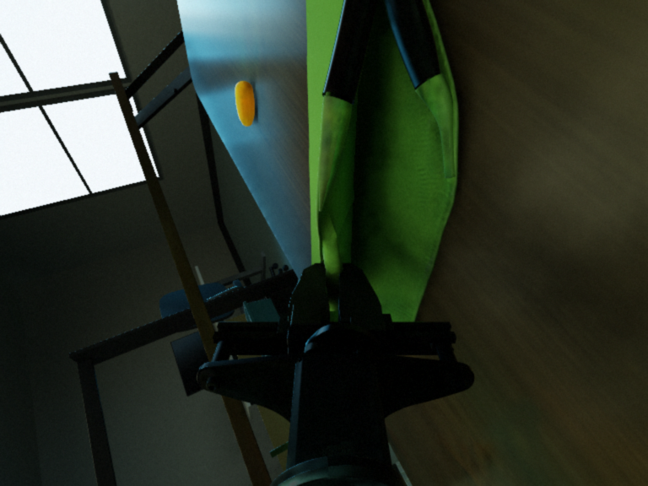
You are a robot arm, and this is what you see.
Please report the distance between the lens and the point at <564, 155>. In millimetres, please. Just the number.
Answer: 119
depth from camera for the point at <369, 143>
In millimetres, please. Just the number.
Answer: 214
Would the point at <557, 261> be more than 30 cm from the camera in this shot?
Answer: no
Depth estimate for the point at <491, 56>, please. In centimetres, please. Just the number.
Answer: 13.0
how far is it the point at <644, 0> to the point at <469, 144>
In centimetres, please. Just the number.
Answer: 6.7
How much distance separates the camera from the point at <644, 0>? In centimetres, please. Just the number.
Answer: 9.0
